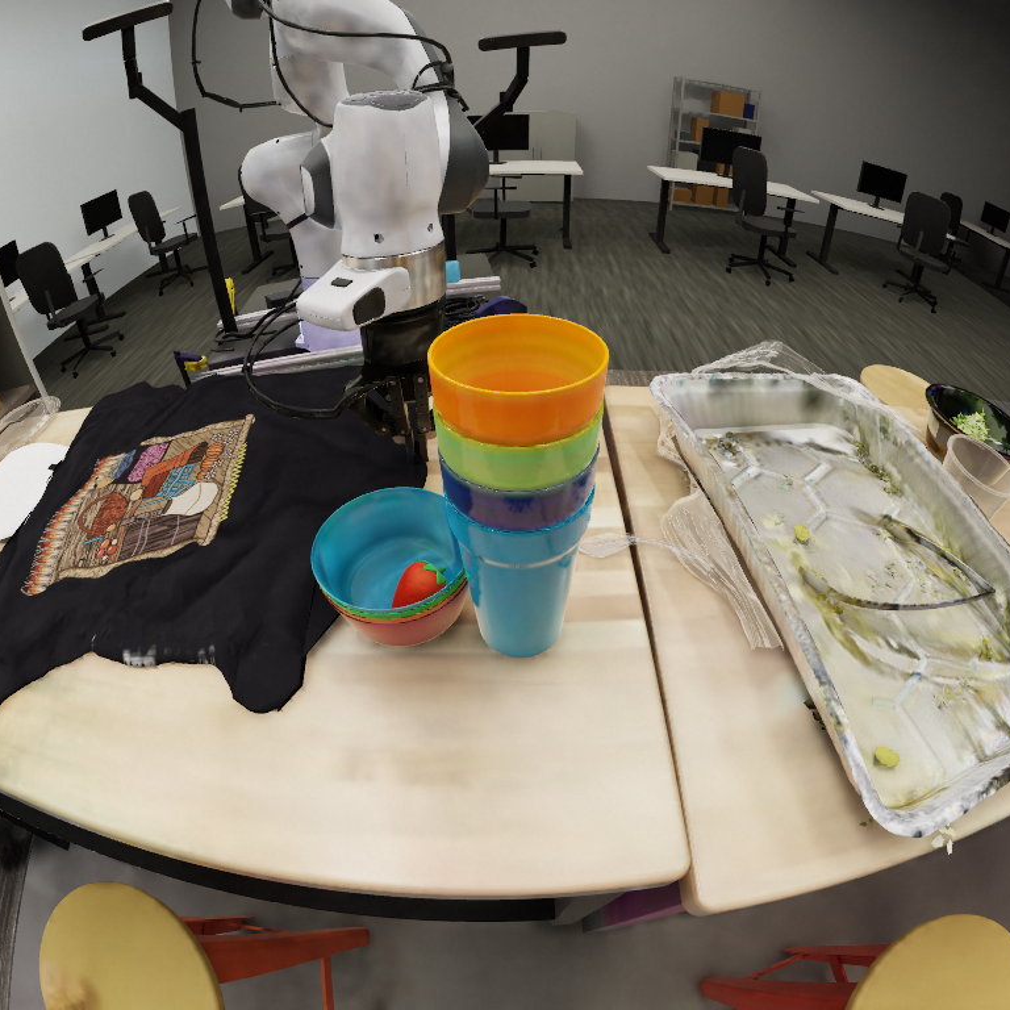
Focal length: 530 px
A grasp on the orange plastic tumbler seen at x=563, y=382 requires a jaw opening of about 80 millimetres.
